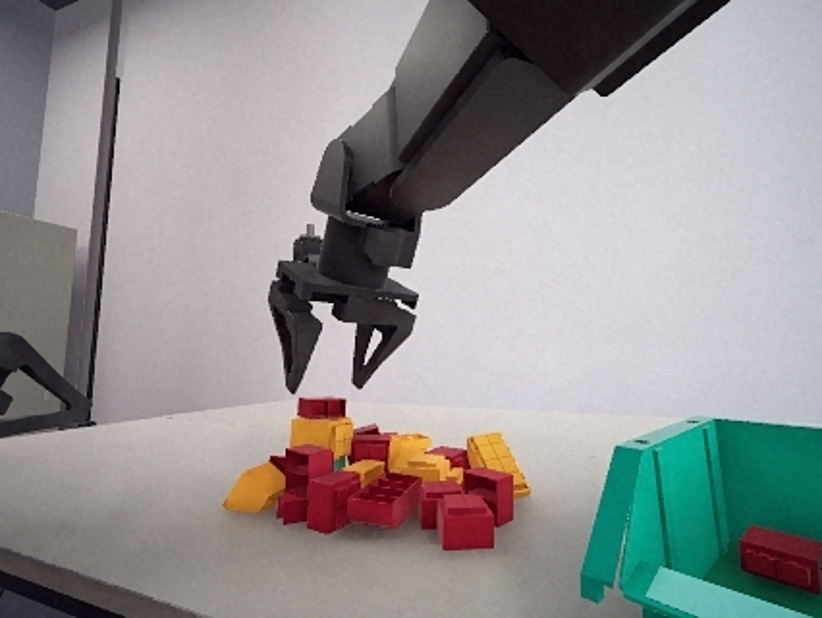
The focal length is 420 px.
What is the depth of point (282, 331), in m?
0.338
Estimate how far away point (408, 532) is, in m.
0.282
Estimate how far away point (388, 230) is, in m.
0.310
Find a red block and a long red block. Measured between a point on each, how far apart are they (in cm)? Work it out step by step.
Red block: pixel (323, 406), depth ≈ 35.8 cm
Long red block: pixel (375, 510), depth ≈ 26.9 cm
Gap across the image ≈ 7.5 cm
Depth gap = 35.8 − 26.9 = 8.9 cm
Total distance = √(gap across the image² + depth gap²) = √(7.5² + 8.9²) = 11.6 cm
